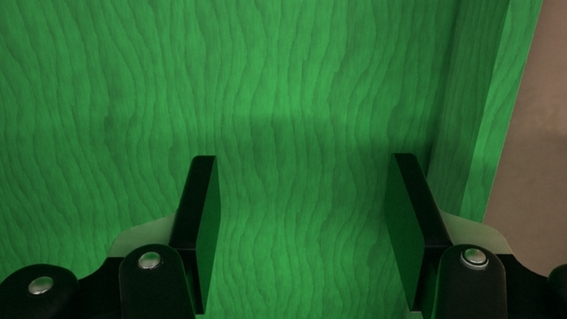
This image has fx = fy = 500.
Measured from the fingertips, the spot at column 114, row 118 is 7.6 centimeters away.
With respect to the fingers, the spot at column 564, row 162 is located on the right.
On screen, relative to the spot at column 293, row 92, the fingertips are lower.
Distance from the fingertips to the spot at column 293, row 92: 4.1 centimeters.
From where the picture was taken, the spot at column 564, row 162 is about 19.2 centimeters away.
